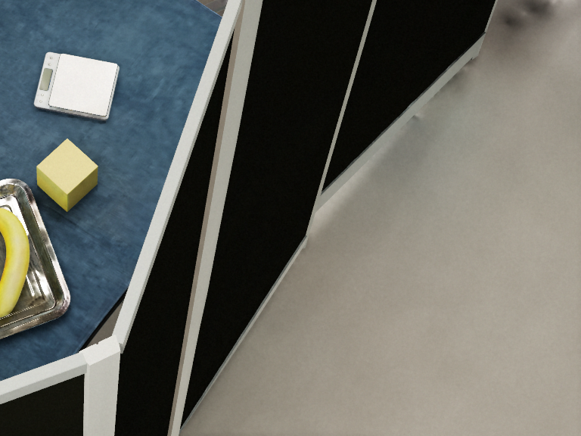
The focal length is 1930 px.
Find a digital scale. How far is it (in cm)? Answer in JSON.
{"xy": [71, 81], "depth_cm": 316.5}
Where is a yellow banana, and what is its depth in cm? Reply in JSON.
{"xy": [4, 223], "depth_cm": 304.0}
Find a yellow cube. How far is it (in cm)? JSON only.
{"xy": [57, 172], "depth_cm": 304.0}
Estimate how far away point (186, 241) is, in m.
2.464
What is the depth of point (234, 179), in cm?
271.2
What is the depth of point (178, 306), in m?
2.724
